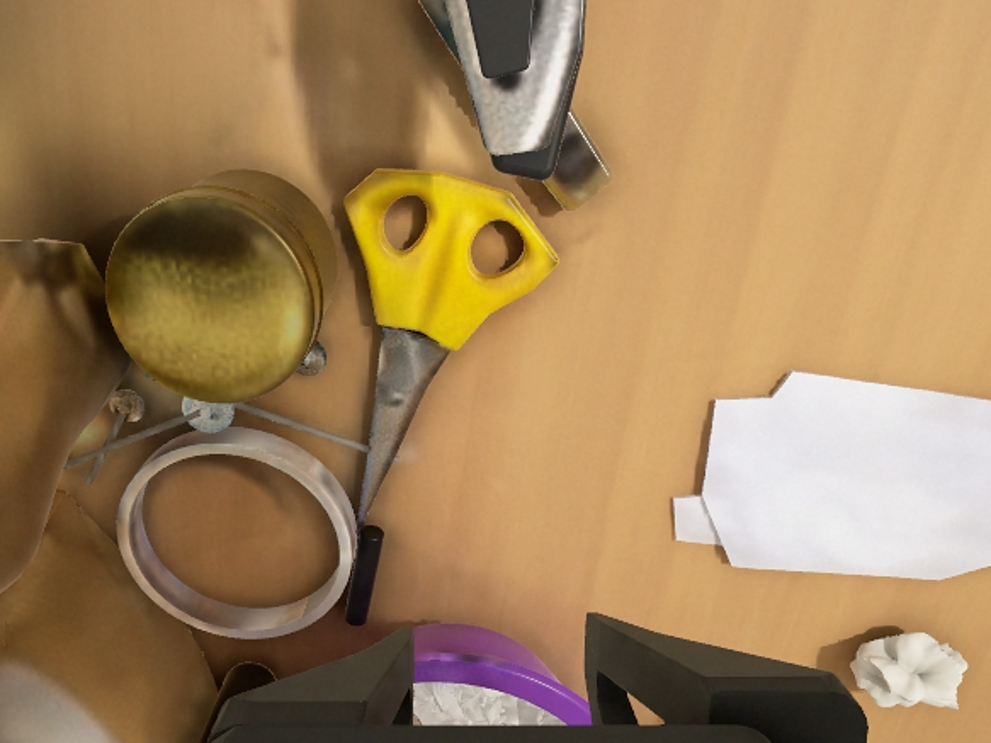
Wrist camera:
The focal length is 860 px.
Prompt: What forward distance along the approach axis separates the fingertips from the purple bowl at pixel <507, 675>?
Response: 108 millimetres

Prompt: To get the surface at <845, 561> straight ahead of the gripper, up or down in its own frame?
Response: down

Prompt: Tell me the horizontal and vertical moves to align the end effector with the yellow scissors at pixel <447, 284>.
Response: 11 millimetres left, 64 millimetres up

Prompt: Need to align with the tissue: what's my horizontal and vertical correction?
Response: 171 millimetres right, 95 millimetres down

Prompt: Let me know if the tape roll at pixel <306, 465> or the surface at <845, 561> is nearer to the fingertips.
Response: the tape roll

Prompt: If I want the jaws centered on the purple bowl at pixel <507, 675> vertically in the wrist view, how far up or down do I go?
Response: 73 millimetres down

